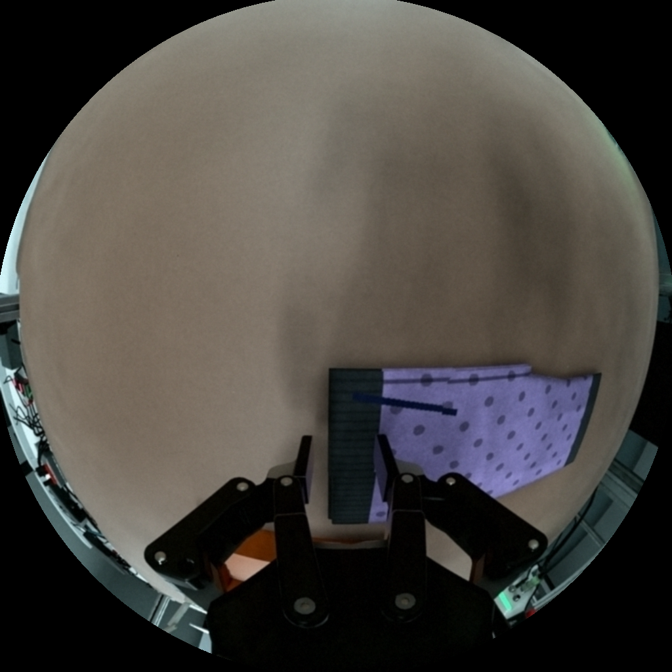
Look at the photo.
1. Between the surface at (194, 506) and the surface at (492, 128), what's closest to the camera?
the surface at (492, 128)
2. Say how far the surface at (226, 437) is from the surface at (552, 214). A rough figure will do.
about 0.33 metres
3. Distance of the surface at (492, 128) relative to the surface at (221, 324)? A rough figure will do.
about 0.26 metres
